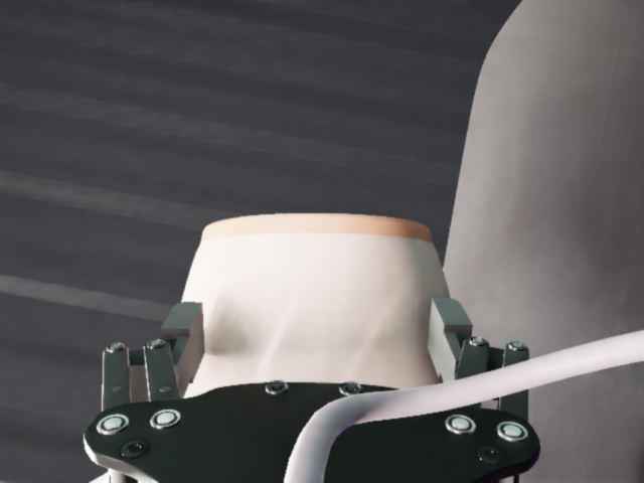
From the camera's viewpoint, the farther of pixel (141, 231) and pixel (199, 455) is pixel (141, 231).
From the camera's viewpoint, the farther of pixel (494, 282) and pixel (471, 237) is pixel (471, 237).
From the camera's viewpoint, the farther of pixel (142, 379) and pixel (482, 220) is pixel (482, 220).
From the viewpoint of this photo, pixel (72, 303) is 39.1 inches away.
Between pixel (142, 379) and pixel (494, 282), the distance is 19.7 inches.
